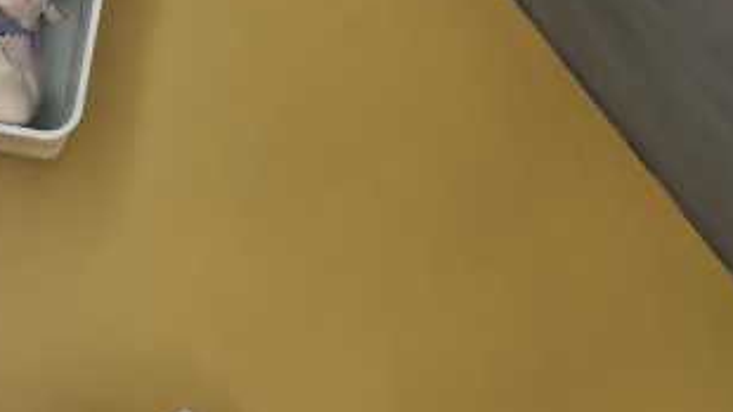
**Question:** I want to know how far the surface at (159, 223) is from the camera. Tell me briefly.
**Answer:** Approximately 4.54 m.

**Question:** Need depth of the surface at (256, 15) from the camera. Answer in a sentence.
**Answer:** It's about 4.57 m away.

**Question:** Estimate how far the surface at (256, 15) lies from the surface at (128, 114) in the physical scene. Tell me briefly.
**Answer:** Straight line: 0.13 m.

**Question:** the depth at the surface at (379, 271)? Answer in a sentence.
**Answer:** I'd say 4.55 m.

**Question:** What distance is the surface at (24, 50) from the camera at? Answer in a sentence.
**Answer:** It's roughly 4.46 m from the lens.

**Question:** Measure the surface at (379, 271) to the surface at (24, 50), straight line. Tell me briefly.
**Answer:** About 0.33 m, straight-line.

